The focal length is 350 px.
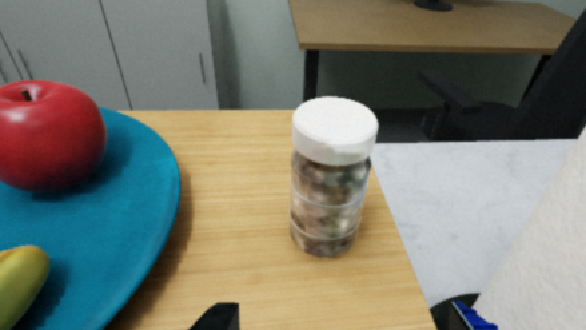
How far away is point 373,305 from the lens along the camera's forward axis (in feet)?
0.62

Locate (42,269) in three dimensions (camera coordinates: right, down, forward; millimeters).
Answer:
(-119, 49, 181)

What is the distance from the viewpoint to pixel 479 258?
38.8cm

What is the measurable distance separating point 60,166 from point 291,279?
15.3 centimetres

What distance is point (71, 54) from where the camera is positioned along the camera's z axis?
61.15 inches

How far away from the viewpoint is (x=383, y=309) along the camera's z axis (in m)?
0.19

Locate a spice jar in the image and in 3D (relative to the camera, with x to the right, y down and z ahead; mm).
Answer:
(321, 233), at (16, 38, 196)

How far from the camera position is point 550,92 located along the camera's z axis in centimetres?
85.7

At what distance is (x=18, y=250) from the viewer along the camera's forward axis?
7.13 inches

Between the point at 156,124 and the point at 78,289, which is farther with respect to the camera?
the point at 156,124

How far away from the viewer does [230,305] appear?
0.370ft

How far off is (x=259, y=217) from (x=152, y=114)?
164 millimetres

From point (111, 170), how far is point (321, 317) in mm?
180

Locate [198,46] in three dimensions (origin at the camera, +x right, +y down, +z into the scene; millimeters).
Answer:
(-404, -517, 1559)

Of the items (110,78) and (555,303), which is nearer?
(555,303)

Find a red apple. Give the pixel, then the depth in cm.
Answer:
[55, 138], 21.6 cm

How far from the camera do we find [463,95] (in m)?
1.06

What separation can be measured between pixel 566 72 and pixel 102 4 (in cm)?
160.4

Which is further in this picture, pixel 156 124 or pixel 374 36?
pixel 374 36
